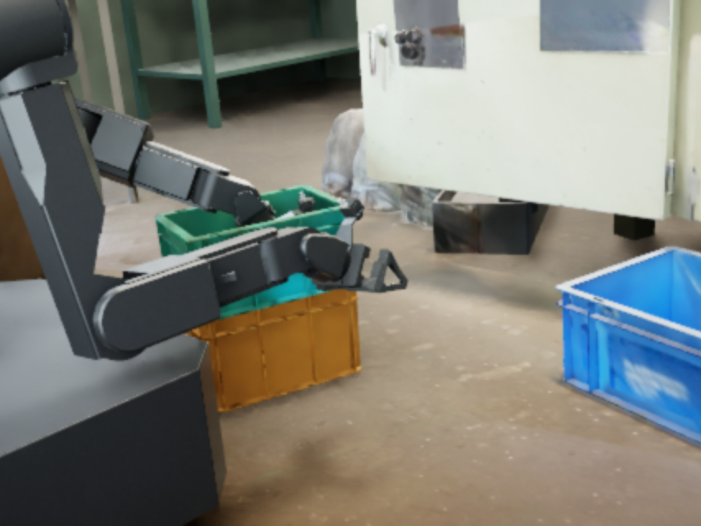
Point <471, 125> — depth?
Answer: roughly 1.97 metres
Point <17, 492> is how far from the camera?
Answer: roughly 1.10 metres
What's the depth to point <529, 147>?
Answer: roughly 1.89 metres
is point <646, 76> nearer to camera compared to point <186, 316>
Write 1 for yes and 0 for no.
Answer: 0
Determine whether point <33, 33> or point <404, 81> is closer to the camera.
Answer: point <33, 33>
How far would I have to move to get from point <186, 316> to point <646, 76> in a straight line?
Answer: roughly 0.97 metres
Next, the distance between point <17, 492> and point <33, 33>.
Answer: roughly 0.52 metres
